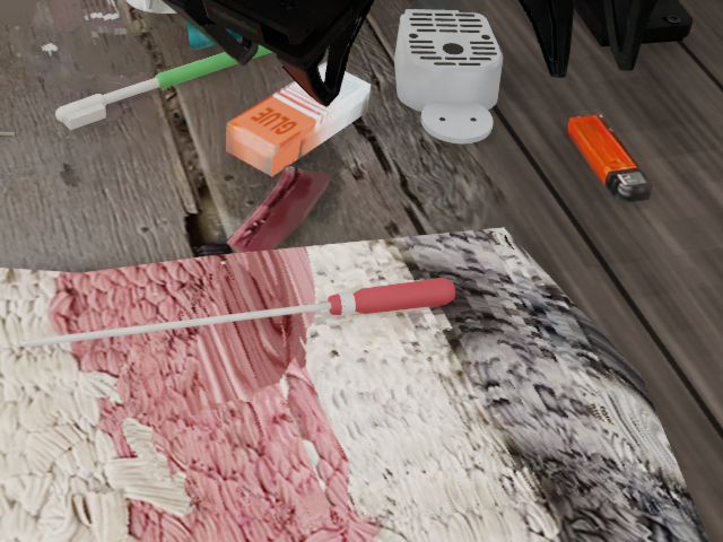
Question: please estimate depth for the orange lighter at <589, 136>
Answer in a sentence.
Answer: The camera is separated from the orange lighter at <589, 136> by 91.6 centimeters.

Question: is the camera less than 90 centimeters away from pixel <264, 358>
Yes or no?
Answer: Yes

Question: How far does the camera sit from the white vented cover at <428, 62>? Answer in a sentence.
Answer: From the look of it, the white vented cover at <428, 62> is 92.5 centimeters from the camera.

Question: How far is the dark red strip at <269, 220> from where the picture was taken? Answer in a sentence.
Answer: From where the picture was taken, the dark red strip at <269, 220> is about 82.7 centimeters away.

